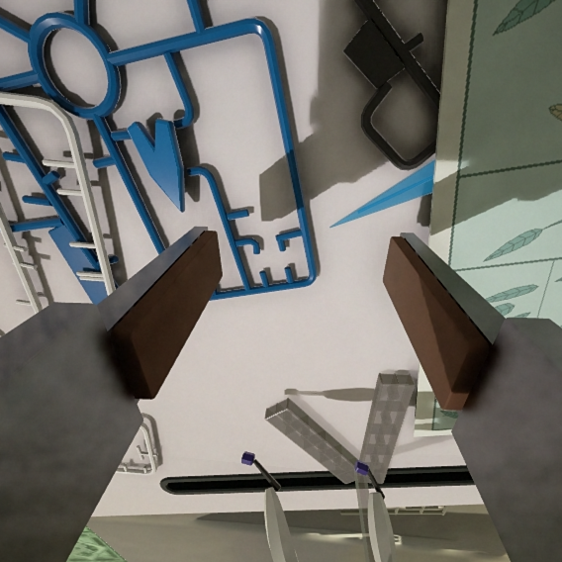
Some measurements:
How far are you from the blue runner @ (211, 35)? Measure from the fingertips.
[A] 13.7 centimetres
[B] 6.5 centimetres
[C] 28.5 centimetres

B

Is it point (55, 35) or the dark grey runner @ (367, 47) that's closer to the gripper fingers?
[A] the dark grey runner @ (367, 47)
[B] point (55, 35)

A

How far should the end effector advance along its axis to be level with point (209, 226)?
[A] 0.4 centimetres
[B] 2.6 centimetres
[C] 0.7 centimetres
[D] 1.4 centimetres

B

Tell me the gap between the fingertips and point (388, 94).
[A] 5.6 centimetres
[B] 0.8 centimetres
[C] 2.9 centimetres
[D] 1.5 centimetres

A

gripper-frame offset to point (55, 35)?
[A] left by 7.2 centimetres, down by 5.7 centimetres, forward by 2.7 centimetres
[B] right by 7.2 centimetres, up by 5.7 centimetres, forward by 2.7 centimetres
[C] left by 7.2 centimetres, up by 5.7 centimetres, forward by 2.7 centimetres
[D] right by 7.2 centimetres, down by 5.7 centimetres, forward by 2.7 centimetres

C

